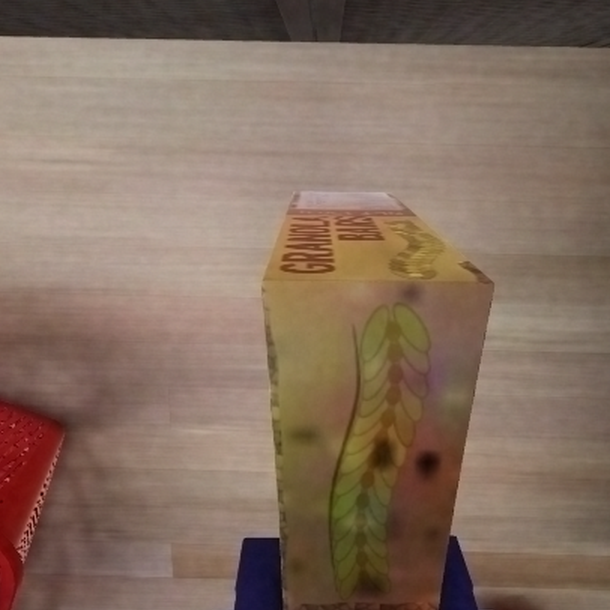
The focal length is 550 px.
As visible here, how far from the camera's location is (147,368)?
0.398 meters

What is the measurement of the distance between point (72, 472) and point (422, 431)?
16.01 inches

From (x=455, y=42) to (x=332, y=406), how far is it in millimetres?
731

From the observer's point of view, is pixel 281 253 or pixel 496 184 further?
pixel 496 184

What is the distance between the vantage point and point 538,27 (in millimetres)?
617

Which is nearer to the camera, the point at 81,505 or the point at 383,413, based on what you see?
the point at 383,413

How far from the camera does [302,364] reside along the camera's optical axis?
8.4cm

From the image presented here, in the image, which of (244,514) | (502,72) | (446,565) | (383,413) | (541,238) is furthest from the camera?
(244,514)

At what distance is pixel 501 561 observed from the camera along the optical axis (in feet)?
1.432

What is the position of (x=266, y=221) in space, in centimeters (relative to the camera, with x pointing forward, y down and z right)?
(36.4, -5.5, -2.5)

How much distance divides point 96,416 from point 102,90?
0.227 metres

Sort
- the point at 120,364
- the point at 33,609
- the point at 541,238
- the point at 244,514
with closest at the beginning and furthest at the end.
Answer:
1. the point at 541,238
2. the point at 120,364
3. the point at 244,514
4. the point at 33,609

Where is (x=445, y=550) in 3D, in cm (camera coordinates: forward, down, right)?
(9.5, 4.3, 2.4)

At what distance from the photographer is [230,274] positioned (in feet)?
1.231

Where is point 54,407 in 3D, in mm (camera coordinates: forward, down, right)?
(410, 76, -184)

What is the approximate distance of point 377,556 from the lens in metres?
0.095

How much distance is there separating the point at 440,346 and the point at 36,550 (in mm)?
478

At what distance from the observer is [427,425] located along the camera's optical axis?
88 mm

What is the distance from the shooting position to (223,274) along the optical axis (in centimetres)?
37.5

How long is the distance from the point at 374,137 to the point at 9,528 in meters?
0.304

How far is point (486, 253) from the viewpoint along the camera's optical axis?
14.33 inches

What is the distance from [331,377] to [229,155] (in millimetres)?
292

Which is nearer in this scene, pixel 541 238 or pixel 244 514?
pixel 541 238
